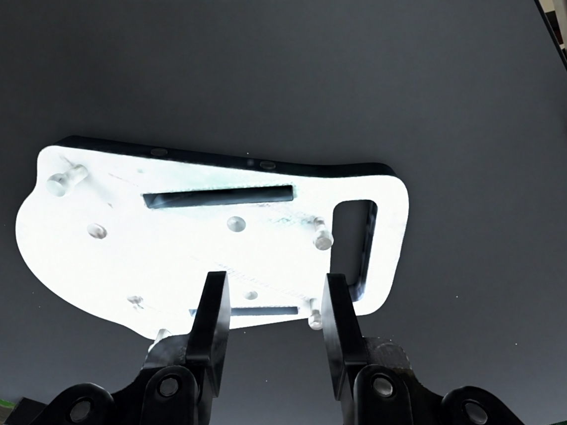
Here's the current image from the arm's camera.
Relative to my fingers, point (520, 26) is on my right.
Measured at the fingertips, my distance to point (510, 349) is 32.5 cm.
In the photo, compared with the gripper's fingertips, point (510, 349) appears lower.
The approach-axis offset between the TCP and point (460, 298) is 9.7 cm.
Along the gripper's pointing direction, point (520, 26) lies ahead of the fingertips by 9.1 cm.
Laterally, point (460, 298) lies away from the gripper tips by 16.8 cm right.
